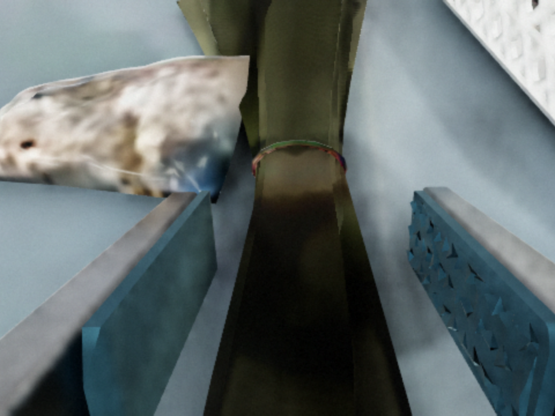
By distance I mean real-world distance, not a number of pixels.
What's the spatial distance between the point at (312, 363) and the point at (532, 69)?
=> I'd say 4.6 inches.
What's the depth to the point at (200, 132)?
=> About 4.4 inches.
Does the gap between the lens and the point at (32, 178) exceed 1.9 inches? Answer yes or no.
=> yes
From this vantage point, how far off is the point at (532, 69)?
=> About 4.8 inches from the camera.
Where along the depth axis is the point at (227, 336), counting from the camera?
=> Roughly 3.1 inches.
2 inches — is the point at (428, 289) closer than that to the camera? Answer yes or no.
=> no
